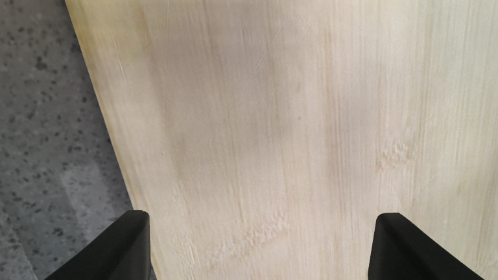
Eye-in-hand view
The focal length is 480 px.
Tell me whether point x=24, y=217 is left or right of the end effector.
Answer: left
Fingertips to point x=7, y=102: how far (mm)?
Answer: 99
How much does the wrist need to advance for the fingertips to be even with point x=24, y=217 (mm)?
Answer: 52
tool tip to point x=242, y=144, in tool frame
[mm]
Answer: left 6, up 1 and forward 58
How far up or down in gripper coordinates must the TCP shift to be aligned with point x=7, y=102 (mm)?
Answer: up 20
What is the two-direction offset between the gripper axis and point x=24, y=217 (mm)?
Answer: left 89 and down 27
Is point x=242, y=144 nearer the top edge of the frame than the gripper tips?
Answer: yes
